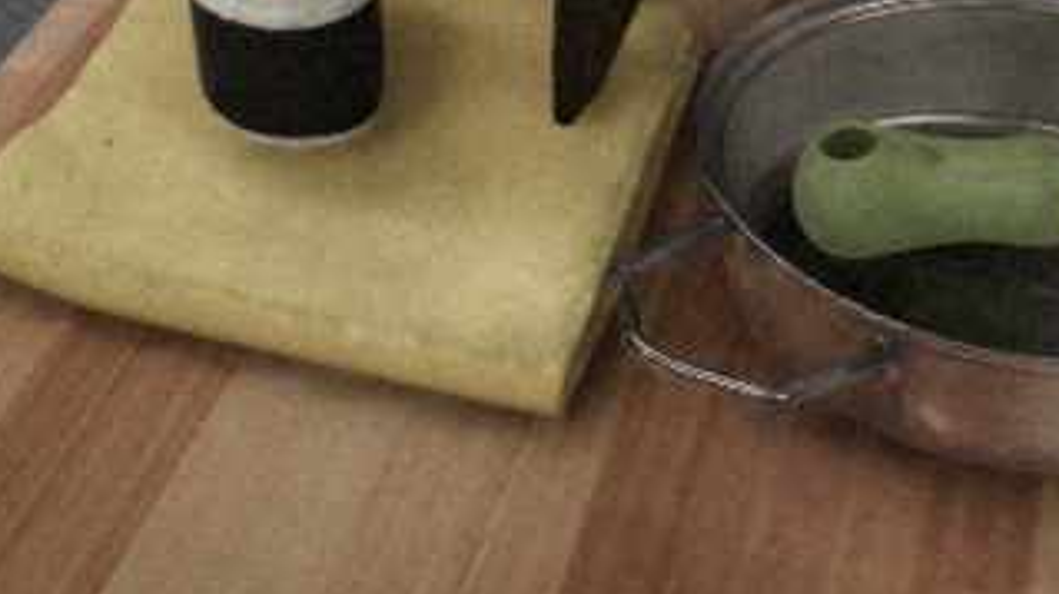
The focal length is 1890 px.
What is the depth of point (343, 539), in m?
0.266
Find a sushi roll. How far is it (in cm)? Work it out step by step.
Location: (287, 14)
Edges: (192, 38), (384, 38)
Span in pixels = 384 − 192 = 192 px
True span ≈ 3.3 cm
Distance = focal length × true span ÷ span in pixels = 1890 × 3.3 ÷ 192 = 32.5 cm
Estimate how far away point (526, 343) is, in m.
0.280
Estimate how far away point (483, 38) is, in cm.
34.9
